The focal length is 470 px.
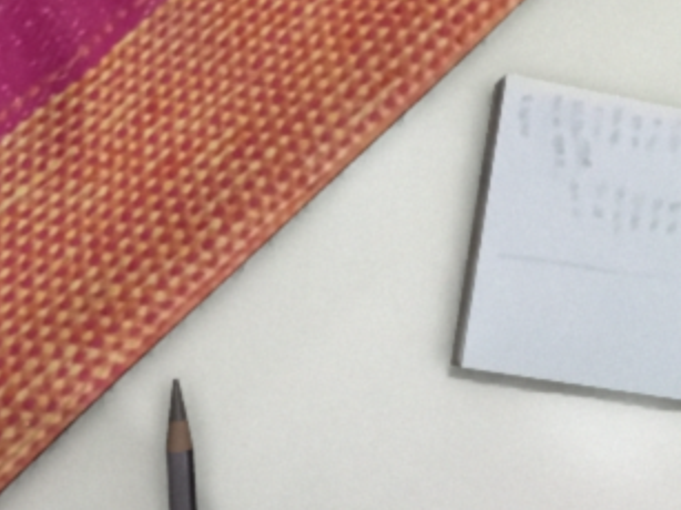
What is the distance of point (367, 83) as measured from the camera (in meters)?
0.17

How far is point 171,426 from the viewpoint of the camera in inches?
5.45

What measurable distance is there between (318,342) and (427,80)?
0.10m

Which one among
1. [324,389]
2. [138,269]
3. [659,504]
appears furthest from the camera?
[659,504]

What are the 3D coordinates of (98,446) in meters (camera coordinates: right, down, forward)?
(-0.081, 0.063, 0.139)

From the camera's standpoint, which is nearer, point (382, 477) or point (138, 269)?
point (138, 269)

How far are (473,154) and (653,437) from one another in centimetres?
11.7

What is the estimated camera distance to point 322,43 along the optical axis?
0.537 feet

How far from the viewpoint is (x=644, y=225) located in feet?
0.60

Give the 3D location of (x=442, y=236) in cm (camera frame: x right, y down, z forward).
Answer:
(3.2, -0.6, 17.7)

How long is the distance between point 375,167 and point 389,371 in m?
0.07

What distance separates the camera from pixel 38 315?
0.425ft

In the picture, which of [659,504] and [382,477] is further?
[659,504]

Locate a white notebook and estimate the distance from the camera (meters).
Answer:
[588, 198], 0.181 meters

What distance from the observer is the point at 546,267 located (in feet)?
0.57

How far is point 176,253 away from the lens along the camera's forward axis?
143mm

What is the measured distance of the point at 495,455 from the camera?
0.17 metres

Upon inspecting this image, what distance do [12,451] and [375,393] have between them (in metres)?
0.12
